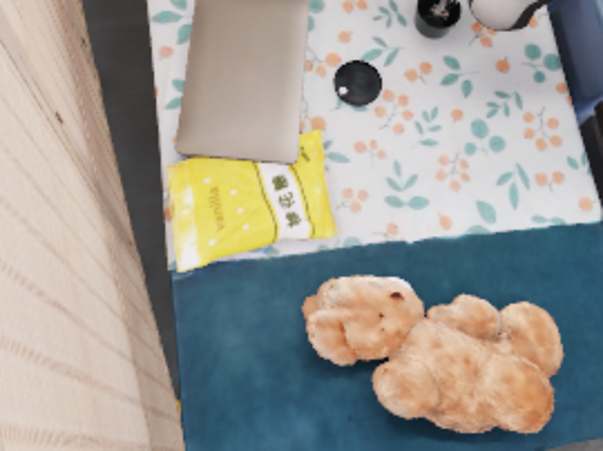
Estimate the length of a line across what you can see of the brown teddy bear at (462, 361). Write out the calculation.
Actual size ~ 34.4 cm
Edge pixels: (308, 333), (549, 377)
Size in pixels = sqrt((549 - 308)**2 + (377 - 333)**2) = 245 px
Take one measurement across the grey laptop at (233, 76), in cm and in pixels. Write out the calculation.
Actual size ~ 19.8 cm
Edge pixels: (185, 72), (303, 82)
Size in pixels = sqrt((303 - 185)**2 + (82 - 72)**2) = 118 px
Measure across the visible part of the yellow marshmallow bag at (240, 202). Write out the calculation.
Actual size ~ 25.2 cm
Edge pixels: (172, 218), (325, 183)
Size in pixels = sqrt((325 - 172)**2 + (218 - 183)**2) = 157 px
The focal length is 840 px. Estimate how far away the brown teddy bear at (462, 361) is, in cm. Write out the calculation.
Depth = focal length * actual size / size in pixels = 840 * 34.4 / 245 = 117.9 cm
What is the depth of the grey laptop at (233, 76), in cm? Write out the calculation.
Depth = focal length * actual size / size in pixels = 840 * 19.8 / 118 = 140.9 cm
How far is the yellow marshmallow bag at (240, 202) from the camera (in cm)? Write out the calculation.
Depth = focal length * actual size / size in pixels = 840 * 25.2 / 157 = 134.8 cm
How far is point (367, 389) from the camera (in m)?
1.283
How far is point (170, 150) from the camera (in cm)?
139.1
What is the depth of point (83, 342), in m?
0.936
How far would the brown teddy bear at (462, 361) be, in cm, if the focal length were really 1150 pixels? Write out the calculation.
Depth = focal length * actual size / size in pixels = 1150 * 34.4 / 245 = 161.5 cm
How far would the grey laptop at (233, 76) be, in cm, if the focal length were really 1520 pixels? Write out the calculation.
Depth = focal length * actual size / size in pixels = 1520 * 19.8 / 118 = 255.1 cm
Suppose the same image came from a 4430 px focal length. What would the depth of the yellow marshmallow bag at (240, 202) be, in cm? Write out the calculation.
Depth = focal length * actual size / size in pixels = 4430 * 25.2 / 157 = 711.1 cm
